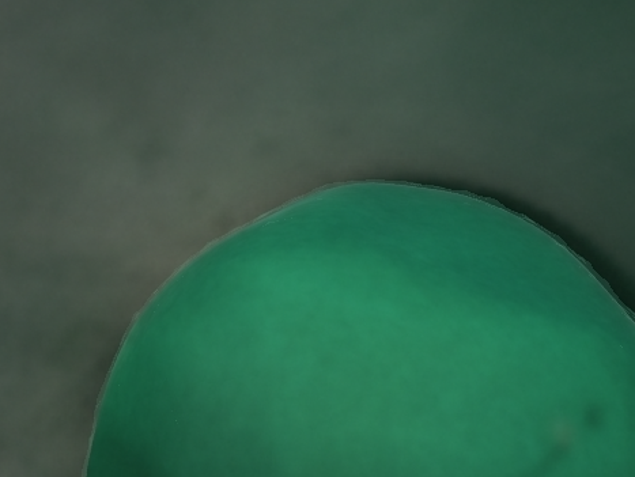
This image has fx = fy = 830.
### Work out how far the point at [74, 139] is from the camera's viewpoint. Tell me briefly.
Roughly 11.2 cm from the viewpoint.

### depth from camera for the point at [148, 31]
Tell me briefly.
Its depth is about 10.5 cm.

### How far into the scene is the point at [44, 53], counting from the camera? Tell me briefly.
10.3 cm.

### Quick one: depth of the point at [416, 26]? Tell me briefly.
I'd say 10.5 cm.

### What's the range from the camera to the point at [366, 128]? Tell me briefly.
About 11.7 cm.

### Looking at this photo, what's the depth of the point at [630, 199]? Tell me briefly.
10.6 cm, roughly.

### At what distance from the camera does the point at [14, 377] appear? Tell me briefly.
Somewhere near 11.9 cm.

